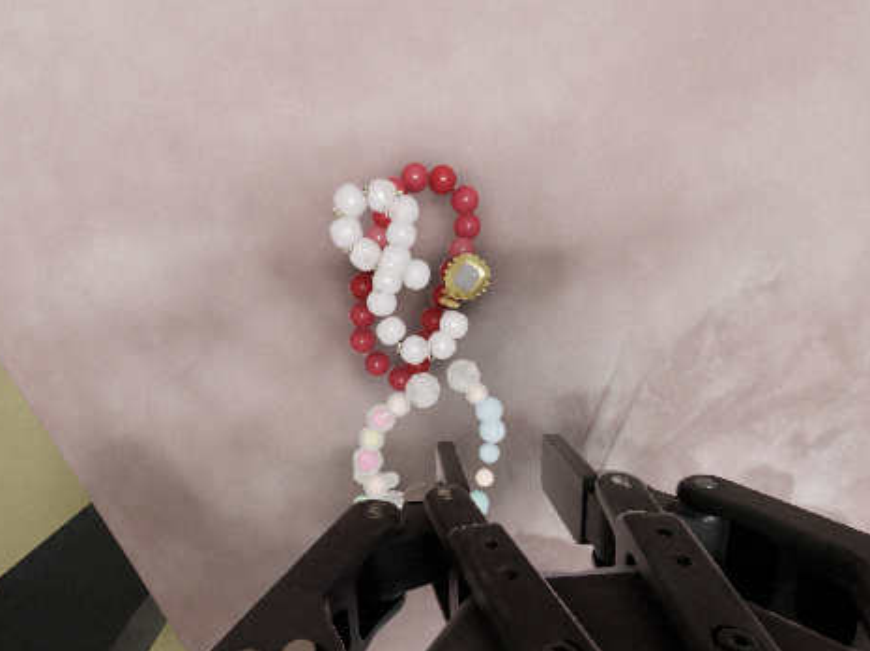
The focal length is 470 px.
### Tell me whether the jaws would still fall short of the red bead bracelet at column 463, row 231 once pushed 0.05 metres along their axis. (yes/no)
No

### Relative to the fingertips, is the colourful charm bracelet at column 369, row 459 or the white bead bracelet at column 399, row 208 nearer? Tell me briefly.
The nearer one: the colourful charm bracelet.

### Tell me the horizontal and vertical moves to align the end effector with the red bead bracelet at column 463, row 231. (in metres) Answer in a sentence.
0.012 metres left and 0.080 metres up should do it.

### From the hand camera, give the spot at column 552, row 83's vertical offset from the gripper centerline. (in metres) Tell me briefly.
Estimate: 0.129 metres up.

### What is the lateral distance, with direction, from the gripper tips to the spot at column 552, row 83, in metres? Tell me briefly.
From here, 0.019 metres right.

### How far should the hand move laterally to line up with the spot at column 850, row 188, in metres? Tell me briefly.
Probably 0.130 metres right.

### I'd like to know the vertical offset, gripper frame, from my fingers' line to the spot at column 850, row 188. (in metres) Tell me briefly.
0.095 metres up.

